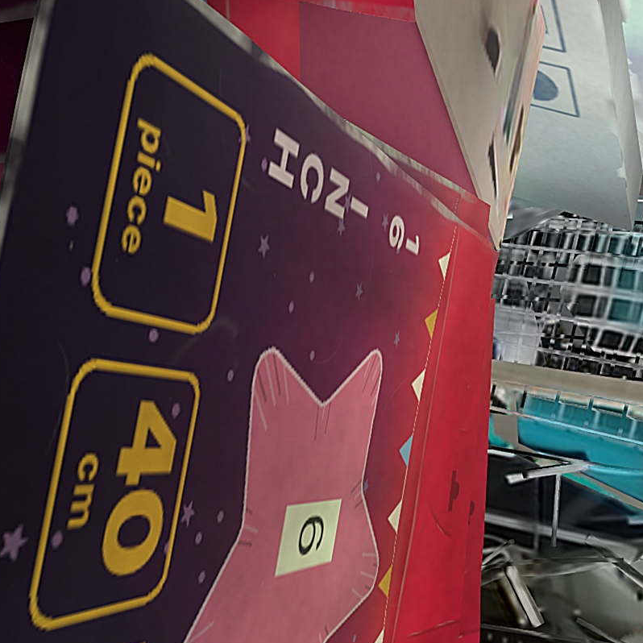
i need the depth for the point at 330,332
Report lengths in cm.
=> Approximately 21.6cm.
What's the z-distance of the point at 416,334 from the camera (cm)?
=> Approximately 27.1cm.
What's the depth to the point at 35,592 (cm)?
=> Approximately 13.4cm.
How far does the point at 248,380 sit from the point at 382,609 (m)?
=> Approximately 0.122m.
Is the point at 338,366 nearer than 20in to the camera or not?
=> Yes.
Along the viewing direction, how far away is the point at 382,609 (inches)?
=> Approximately 10.8in.
